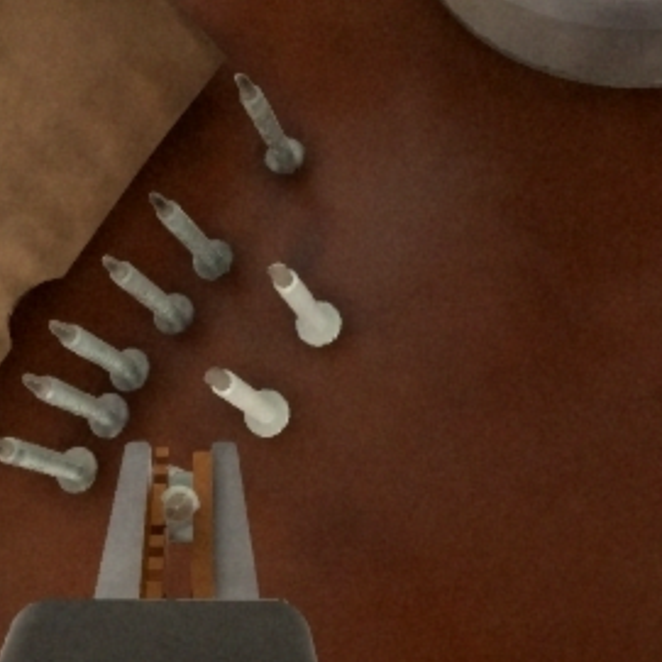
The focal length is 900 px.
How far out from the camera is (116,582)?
12.8cm

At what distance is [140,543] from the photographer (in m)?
0.134

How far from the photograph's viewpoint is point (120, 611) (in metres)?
0.074

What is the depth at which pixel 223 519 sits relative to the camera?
0.139 meters

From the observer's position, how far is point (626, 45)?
249 mm

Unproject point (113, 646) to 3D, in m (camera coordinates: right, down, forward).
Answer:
(-0.016, 0.022, 0.069)

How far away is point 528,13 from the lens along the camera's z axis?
25.1 cm

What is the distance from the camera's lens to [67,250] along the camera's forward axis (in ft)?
0.931

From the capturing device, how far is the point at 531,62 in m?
0.274

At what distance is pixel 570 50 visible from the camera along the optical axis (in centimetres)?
25.9
